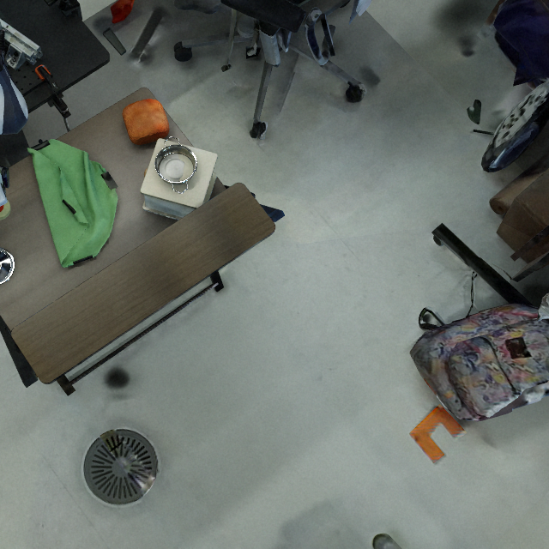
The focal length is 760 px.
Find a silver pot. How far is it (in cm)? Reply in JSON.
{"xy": [173, 172], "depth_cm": 179.7}
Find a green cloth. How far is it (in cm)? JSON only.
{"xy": [76, 189], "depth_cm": 188.8}
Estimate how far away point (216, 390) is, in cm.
247.4
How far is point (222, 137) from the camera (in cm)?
274.8
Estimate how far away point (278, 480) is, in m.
2.400
